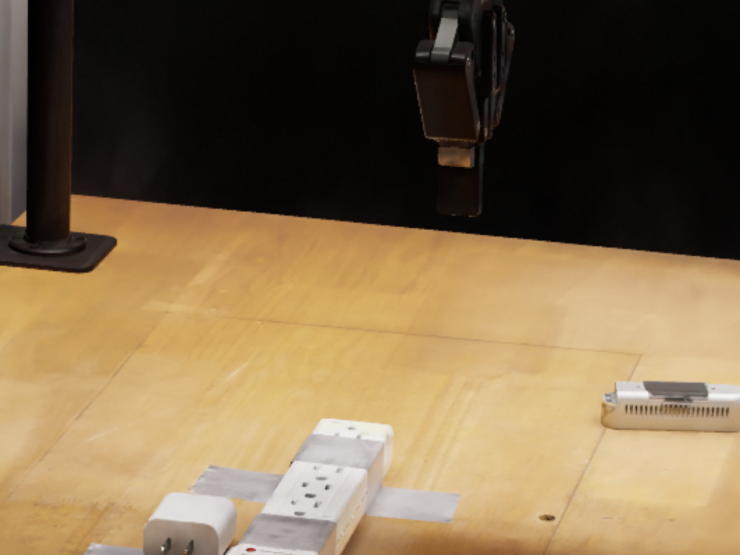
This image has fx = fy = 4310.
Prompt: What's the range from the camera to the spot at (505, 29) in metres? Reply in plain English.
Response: That's 2.23 meters.

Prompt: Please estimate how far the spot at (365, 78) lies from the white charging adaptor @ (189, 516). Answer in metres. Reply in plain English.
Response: Around 0.68 meters, point to point.

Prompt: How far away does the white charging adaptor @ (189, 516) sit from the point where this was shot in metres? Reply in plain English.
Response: 2.32 meters.

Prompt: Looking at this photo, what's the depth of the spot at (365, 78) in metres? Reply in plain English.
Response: I'd estimate 2.94 meters.

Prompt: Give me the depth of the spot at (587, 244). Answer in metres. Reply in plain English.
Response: Maybe 2.95 meters.

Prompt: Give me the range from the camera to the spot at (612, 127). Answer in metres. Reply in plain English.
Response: The spot at (612, 127) sits about 2.92 meters away.

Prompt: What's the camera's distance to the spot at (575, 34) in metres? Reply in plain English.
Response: Close to 2.91 meters.

